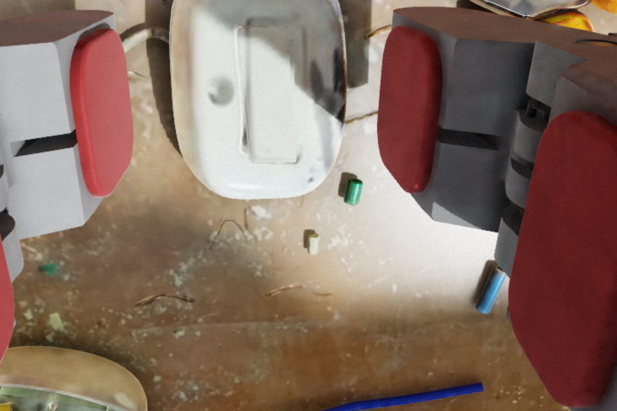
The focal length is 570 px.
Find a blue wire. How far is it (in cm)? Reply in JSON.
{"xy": [373, 403], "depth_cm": 21.1}
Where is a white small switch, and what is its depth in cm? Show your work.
Position in the image: (284, 104)
Edge pixels: (170, 82), (346, 82)
Span in pixels = 346 - 170 = 176 px
Physical span ≈ 4.5 cm
Depth = focal length · physical span / span in pixels = 570 · 4.5 / 176 = 14.6 cm
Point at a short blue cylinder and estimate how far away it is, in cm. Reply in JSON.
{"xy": [496, 280], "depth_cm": 19.1}
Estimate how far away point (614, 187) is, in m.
0.053
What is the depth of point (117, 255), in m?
0.182
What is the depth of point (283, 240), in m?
0.184
